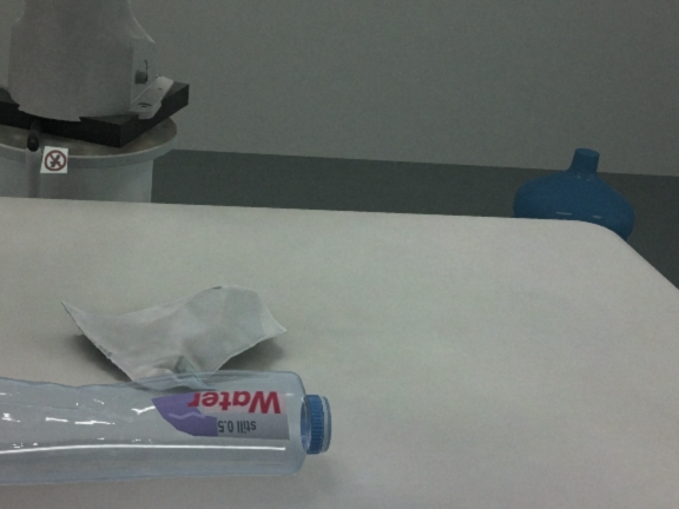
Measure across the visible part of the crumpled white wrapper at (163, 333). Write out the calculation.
Actual size ≈ 12.4 cm
Edge pixels: (91, 341), (277, 323)
Size in pixels = √((277 − 91)² + (341 − 323)²) = 187 px
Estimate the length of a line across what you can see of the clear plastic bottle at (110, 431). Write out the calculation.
Actual size ≈ 5.3 cm
Edge pixels: (110, 384), (111, 481)
Size in pixels = √((111 − 110)² + (481 − 384)²) = 97 px
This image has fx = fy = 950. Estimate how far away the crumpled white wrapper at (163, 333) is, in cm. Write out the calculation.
Depth = focal length × actual size / size in pixels = 950 × 12.4 / 187 = 63.0 cm
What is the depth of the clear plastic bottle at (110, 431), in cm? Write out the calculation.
Depth = focal length × actual size / size in pixels = 950 × 5.3 / 97 = 51.9 cm
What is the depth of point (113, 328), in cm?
65.7
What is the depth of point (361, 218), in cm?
91.4
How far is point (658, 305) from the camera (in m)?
0.818
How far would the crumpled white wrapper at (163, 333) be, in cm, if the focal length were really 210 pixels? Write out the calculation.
Depth = focal length × actual size / size in pixels = 210 × 12.4 / 187 = 13.9 cm
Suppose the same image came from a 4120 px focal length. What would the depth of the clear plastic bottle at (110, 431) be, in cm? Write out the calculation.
Depth = focal length × actual size / size in pixels = 4120 × 5.3 / 97 = 225.1 cm
